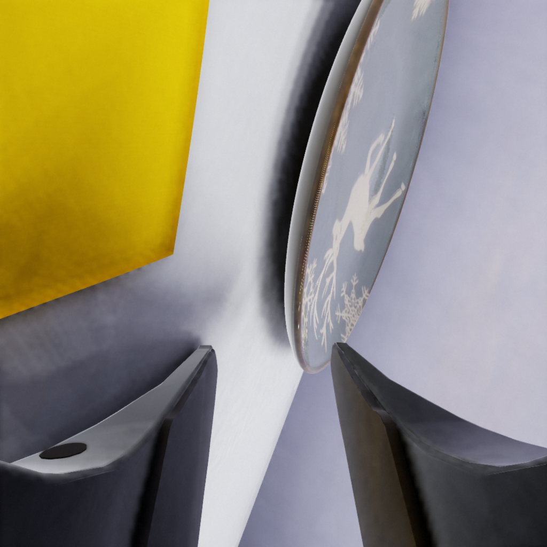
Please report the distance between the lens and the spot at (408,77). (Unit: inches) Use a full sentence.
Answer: The distance from the camera to the spot at (408,77) is 10.6 inches.
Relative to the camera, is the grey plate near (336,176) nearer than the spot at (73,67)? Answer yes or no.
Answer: No
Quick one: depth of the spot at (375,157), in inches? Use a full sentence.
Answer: The spot at (375,157) has a depth from the camera of 10.5 inches.
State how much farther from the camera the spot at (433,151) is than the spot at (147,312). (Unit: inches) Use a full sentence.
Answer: The spot at (433,151) is farther from the camera than the spot at (147,312) by 11.8 inches.
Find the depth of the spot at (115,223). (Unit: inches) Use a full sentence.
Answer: The spot at (115,223) appears at a camera distance of 3.4 inches.
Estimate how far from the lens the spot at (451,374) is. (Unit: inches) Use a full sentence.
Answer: From the lens, the spot at (451,374) is about 14.4 inches away.
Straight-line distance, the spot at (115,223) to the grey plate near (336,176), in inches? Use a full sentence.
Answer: The distance of the spot at (115,223) from the grey plate near (336,176) is about 5.4 inches.
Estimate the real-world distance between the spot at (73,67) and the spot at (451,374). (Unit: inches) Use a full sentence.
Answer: In the real scene, the spot at (73,67) and the spot at (451,374) are separated by 14.3 inches, point to point.
